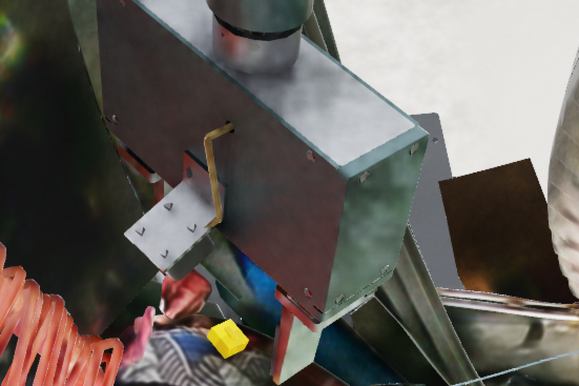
width of the yellow connector near (226, 331), in mm? Format: JSON -> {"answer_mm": 22}
